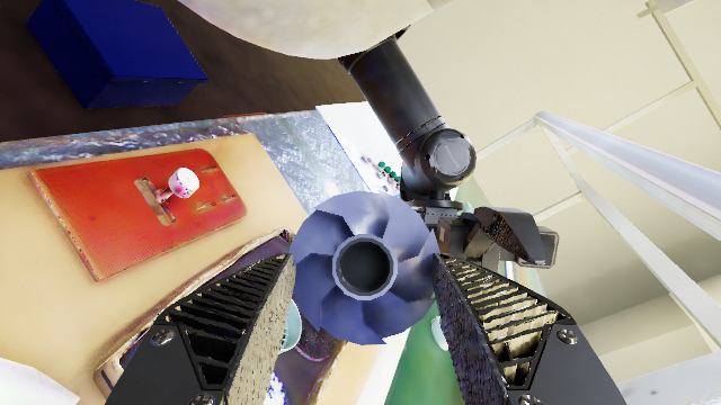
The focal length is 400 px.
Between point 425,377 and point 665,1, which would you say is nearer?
point 425,377

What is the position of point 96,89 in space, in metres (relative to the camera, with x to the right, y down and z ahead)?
(-0.844, -0.362, 1.283)

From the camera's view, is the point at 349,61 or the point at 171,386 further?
the point at 349,61

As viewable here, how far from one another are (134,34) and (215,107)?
1.835ft

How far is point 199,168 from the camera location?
1.530 ft

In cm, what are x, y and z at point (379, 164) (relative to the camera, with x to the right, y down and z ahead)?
(4.7, -9.4, 100.5)

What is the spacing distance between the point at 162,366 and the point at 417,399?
613 mm

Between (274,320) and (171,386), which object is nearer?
(171,386)

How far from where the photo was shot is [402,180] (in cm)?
60.6

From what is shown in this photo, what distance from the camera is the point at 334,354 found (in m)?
0.46

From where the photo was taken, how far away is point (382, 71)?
1.684 feet

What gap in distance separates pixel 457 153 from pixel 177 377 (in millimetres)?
449

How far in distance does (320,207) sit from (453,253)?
282 millimetres

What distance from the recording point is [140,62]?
1358 millimetres

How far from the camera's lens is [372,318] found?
150mm

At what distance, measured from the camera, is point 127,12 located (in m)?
1.44

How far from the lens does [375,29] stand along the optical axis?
0.20 metres
